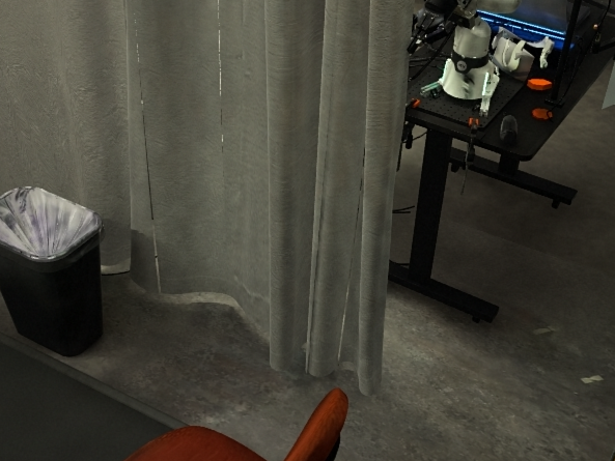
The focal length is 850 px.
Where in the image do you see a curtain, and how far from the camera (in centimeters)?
(259, 249), 292.2 centimeters

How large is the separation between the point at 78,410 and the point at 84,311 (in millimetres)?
335

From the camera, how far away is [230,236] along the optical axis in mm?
3044

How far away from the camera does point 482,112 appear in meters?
2.719

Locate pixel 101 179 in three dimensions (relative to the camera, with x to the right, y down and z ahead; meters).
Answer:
(-0.742, -0.183, 3.099)

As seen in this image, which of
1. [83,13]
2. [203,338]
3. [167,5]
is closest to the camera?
[167,5]

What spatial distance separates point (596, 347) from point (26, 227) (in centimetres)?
209.2

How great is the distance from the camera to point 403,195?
3.860 meters

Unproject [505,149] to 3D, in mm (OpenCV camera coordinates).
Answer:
(611, -249, 2613)

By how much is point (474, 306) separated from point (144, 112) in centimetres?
137.8

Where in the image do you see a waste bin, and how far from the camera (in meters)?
[59, 248], 2.950 meters

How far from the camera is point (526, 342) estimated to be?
314.1 centimetres

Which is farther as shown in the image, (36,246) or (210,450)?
(36,246)

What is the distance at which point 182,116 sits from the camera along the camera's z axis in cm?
276.6

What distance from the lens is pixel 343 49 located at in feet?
7.142

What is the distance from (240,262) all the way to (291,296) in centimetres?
39.4

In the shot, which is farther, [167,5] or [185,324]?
[185,324]

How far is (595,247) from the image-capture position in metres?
3.601

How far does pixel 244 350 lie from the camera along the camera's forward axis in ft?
10.080
